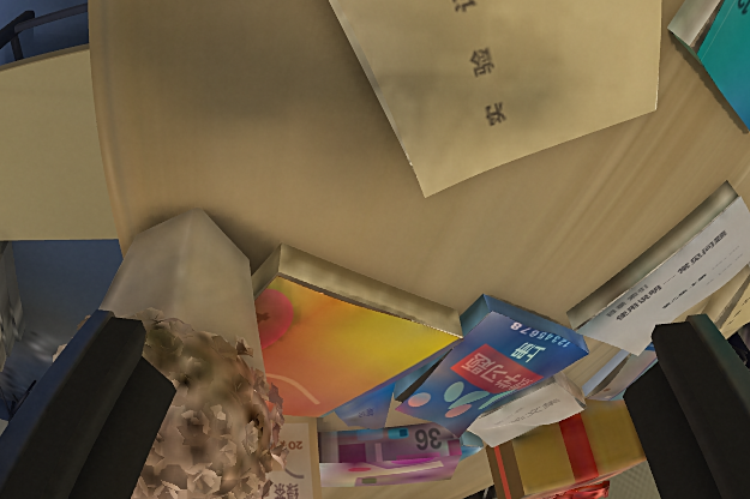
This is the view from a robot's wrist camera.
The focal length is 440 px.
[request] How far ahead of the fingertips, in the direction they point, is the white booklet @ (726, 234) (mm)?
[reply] 193 millimetres more.
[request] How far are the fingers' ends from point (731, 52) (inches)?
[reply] Around 8.6 inches, I'd say.
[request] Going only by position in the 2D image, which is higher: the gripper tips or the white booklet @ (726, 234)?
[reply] The white booklet @ (726, 234) is higher in the 2D image.
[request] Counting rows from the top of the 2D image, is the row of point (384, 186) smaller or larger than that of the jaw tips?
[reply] The row number is smaller for point (384, 186).
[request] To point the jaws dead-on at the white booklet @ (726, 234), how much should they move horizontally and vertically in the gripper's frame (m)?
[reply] It's 0.268 metres to the right and 0.102 metres down in the gripper's frame.
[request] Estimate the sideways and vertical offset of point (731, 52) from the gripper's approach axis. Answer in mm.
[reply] To line the gripper up with point (731, 52) in its own frame, it should move 169 millimetres to the right and 50 millimetres up.
